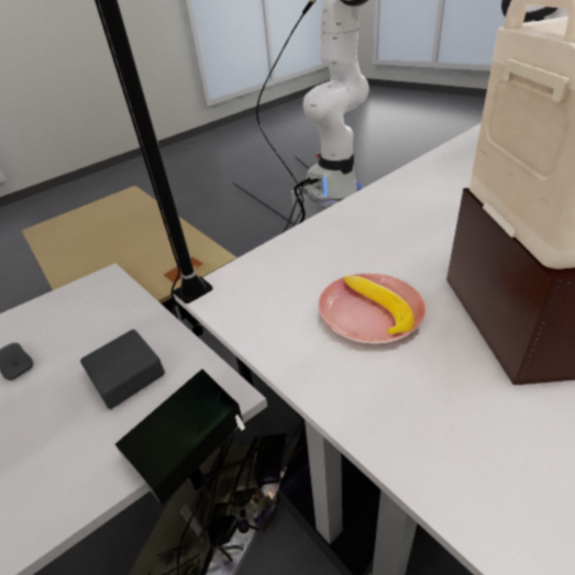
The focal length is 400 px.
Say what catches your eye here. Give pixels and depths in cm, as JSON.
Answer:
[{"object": "yellow banana", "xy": [368, 291], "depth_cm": 81.4}, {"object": "small computer", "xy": [122, 365], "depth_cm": 73.4}, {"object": "mouse", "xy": [21, 361], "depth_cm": 80.2}]

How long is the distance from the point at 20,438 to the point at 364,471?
58.8 cm

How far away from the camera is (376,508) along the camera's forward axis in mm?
1165

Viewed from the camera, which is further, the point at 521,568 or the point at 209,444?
the point at 209,444

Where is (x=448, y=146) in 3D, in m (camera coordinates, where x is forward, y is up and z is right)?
(1.416, 0.488, 0.544)

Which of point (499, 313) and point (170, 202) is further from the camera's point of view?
point (170, 202)

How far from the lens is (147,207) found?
1411 mm

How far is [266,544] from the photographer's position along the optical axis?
119.9 centimetres

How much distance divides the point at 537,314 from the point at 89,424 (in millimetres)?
728

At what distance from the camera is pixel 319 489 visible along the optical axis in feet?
3.11

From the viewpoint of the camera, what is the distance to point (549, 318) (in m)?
0.57

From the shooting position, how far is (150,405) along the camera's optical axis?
72.3 cm

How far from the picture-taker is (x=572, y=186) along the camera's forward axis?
1.572ft

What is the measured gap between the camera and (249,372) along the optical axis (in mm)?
1430

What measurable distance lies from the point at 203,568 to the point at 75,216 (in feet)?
3.95

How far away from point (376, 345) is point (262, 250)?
40.7 centimetres

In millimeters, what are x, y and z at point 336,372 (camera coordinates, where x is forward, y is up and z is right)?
(707, -143, 81)

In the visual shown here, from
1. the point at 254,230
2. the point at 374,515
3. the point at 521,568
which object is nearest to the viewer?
the point at 521,568
